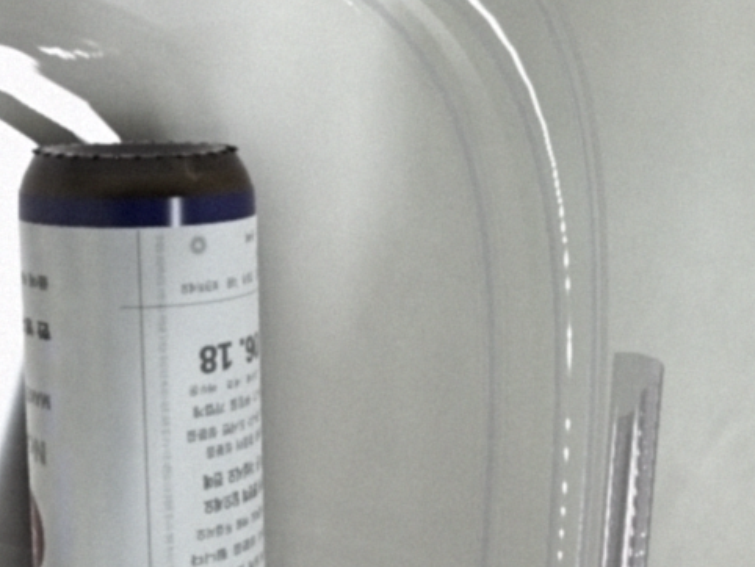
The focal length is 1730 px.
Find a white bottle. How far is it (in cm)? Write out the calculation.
Location: (154, 226)
Endpoints: (28, 455), (261, 449)
Size in the image = √((261 - 28)² + (455 - 449)²) = 233 px
True size ≈ 2.4 cm
Distance = focal length × true size / size in the image = 1730 × 2.4 / 233 = 17.8 cm
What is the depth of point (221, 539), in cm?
17.8
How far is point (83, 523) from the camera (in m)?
0.174
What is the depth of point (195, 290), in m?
0.172
